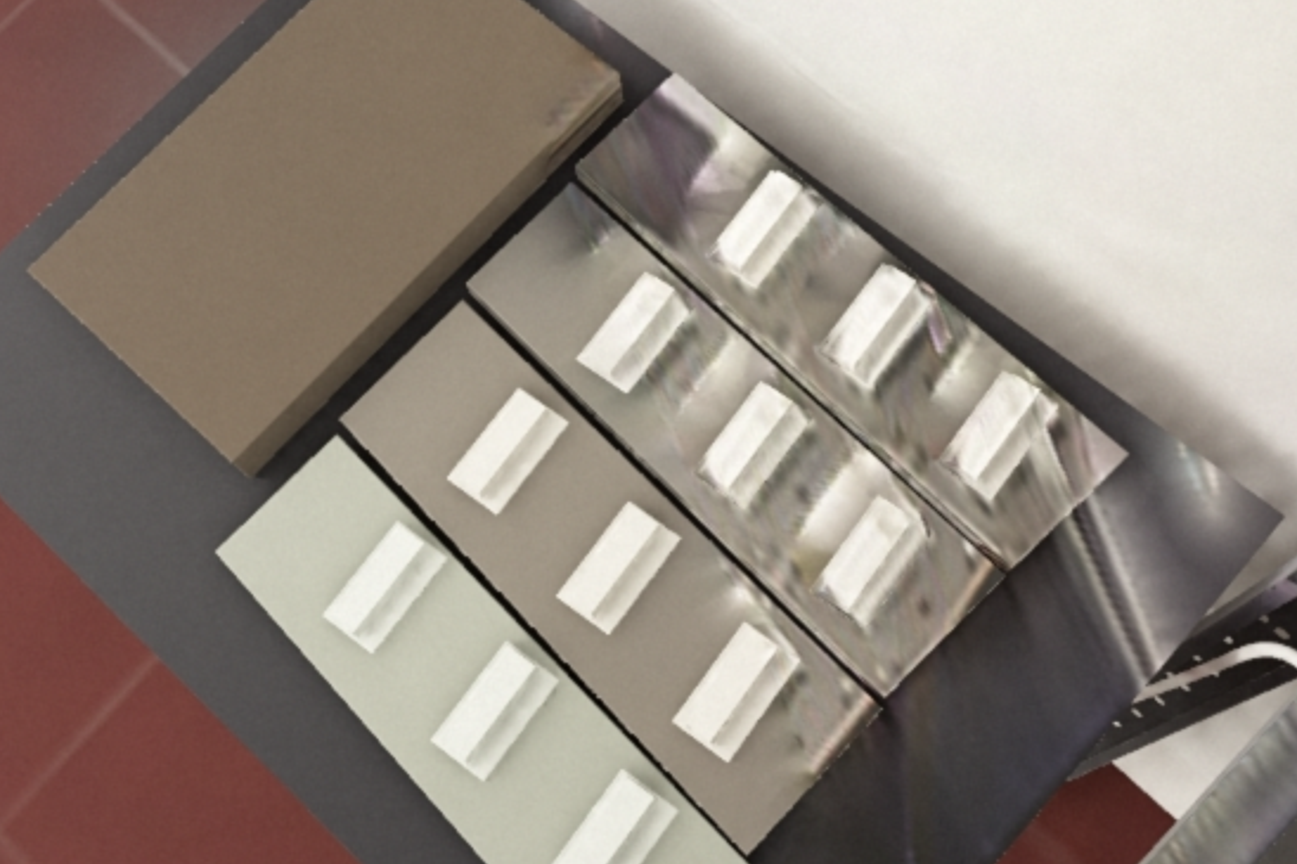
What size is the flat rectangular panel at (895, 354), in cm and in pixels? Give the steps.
Physical size ≈ 32.2 cm
Edges: (632, 112), (1067, 513)
Size in the image = √((1067 − 632)² + (513 − 112)²) = 592 px
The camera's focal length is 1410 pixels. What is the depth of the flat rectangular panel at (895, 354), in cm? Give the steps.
Distance = focal length × physical size ÷ size in the image = 1410 × 32.2 ÷ 592 = 76.7 cm
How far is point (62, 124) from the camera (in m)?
1.747
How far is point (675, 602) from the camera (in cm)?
70.9
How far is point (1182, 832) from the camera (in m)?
0.506
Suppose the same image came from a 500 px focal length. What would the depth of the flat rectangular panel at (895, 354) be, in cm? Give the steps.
Distance = focal length × physical size ÷ size in the image = 500 × 32.2 ÷ 592 = 27.2 cm
